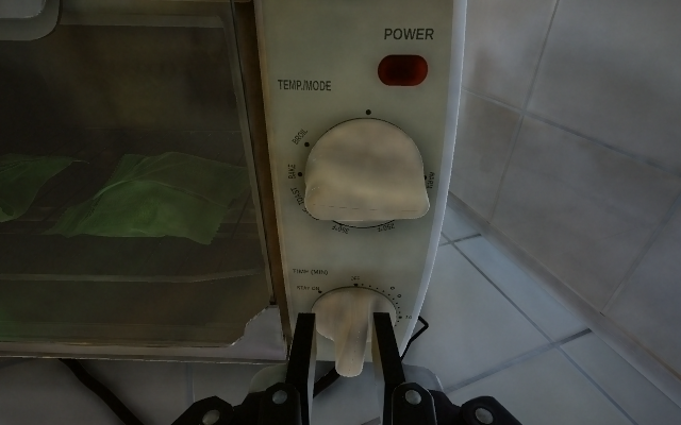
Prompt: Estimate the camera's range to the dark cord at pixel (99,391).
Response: about 18.8 cm

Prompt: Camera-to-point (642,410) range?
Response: about 18.8 cm

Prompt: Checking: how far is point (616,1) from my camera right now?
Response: about 18.7 cm

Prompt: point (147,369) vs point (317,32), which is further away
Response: point (147,369)

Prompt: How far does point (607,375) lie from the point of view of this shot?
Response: about 20.4 cm

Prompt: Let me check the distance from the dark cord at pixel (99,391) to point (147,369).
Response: about 2.4 cm

